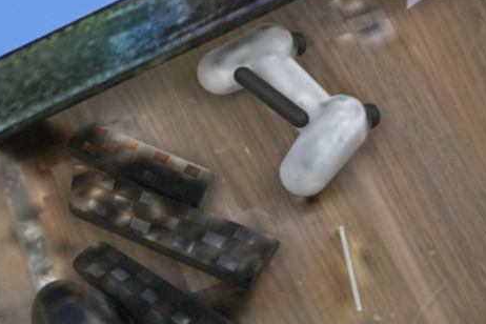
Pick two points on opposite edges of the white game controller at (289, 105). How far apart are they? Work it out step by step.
Physical size: about 14.4 cm
Endpoints: (227, 43), (345, 161)
Size in pixels = sqrt((345 - 227)^2 + (161 - 43)^2) = 167 px
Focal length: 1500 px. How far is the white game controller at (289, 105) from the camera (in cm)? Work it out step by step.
Depth = focal length * physical size / size in pixels = 1500 * 14.4 / 167 = 129.3 cm
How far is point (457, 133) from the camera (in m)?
1.23
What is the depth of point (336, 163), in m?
1.19
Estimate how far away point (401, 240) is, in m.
1.18
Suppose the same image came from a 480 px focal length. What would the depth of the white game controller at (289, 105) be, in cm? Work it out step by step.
Depth = focal length * physical size / size in pixels = 480 * 14.4 / 167 = 41.4 cm
